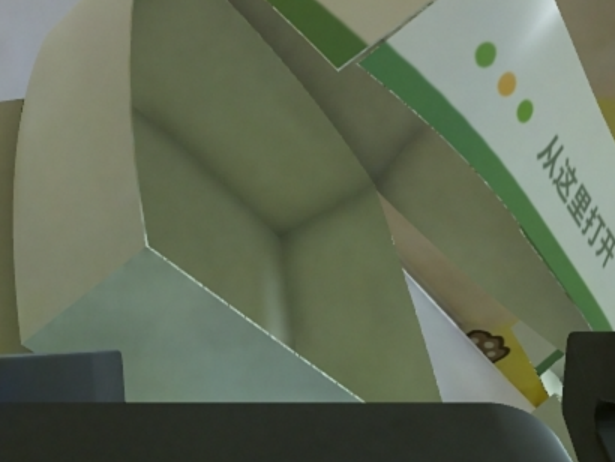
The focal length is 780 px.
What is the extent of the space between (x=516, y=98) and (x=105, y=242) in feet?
0.232

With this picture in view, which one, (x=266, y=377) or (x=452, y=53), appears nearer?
(x=452, y=53)

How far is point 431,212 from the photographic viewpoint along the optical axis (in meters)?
0.250

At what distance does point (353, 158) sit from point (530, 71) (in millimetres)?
133

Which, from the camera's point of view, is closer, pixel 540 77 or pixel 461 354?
pixel 540 77

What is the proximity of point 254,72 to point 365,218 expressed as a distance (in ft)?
0.206

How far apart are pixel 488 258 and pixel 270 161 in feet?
0.248

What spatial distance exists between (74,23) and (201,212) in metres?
0.067

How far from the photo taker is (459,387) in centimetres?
66.9

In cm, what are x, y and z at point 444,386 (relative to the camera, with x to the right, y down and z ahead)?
(11.2, 12.6, 63.3)

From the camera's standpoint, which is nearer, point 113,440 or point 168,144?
point 113,440

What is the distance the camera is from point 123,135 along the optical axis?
0.133m

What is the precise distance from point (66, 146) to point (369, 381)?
0.113 m

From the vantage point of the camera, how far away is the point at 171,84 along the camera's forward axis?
0.225 metres

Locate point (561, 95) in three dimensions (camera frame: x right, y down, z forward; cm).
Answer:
(4.4, -2.3, 13.4)

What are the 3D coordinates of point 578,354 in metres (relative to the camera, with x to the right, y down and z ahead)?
(0.042, 0.019, 0.121)

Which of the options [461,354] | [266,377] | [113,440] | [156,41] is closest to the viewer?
[113,440]

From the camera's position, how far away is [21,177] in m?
0.161

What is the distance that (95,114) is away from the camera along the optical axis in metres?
0.145

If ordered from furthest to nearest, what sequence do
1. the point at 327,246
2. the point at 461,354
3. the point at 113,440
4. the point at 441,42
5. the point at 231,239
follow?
1. the point at 461,354
2. the point at 327,246
3. the point at 231,239
4. the point at 441,42
5. the point at 113,440

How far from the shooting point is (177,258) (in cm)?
20.5

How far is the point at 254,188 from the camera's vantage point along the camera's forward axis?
0.845ft

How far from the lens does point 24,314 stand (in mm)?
144
